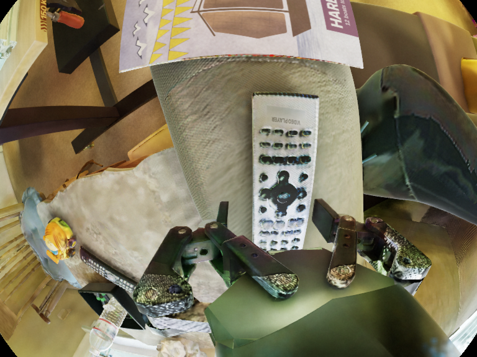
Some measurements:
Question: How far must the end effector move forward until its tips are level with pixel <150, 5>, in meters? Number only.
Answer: 0.013

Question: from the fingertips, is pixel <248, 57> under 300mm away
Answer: yes

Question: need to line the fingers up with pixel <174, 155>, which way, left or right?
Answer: left

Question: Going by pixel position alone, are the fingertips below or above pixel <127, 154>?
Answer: below

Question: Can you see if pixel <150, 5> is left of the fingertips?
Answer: yes

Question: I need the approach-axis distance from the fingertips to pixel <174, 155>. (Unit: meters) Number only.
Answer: 0.158

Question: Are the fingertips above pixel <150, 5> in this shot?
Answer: no

